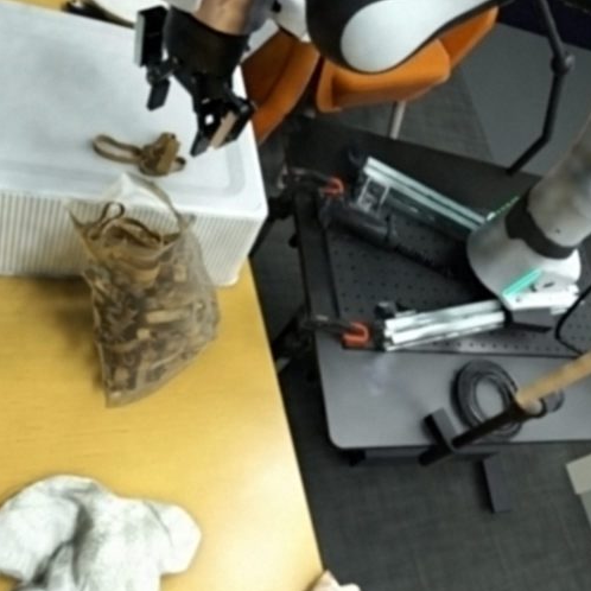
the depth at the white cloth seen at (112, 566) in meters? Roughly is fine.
0.68 metres
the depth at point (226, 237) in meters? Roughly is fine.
0.88 metres
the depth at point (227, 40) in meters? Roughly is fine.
0.64 metres
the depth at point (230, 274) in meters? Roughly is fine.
0.96 metres
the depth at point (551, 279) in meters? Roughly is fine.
1.04 metres
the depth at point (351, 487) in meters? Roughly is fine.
1.71 metres
